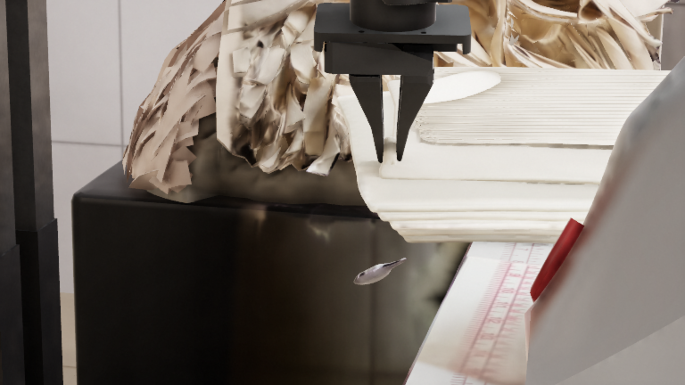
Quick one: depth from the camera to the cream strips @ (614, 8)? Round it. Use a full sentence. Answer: The estimated depth of the cream strips @ (614, 8) from the camera is 195 cm.
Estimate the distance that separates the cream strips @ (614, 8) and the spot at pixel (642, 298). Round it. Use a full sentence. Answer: The 3D distance between the cream strips @ (614, 8) and the spot at pixel (642, 298) comes to 133 cm.
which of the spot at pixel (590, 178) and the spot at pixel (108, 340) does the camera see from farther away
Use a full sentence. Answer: Seen from the camera, of the spot at pixel (590, 178) and the spot at pixel (108, 340) the further one is the spot at pixel (108, 340).
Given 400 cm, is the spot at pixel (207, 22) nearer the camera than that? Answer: Yes
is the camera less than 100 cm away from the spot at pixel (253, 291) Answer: No
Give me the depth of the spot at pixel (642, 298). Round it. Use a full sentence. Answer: The image puts the spot at pixel (642, 298) at a depth of 66 cm.
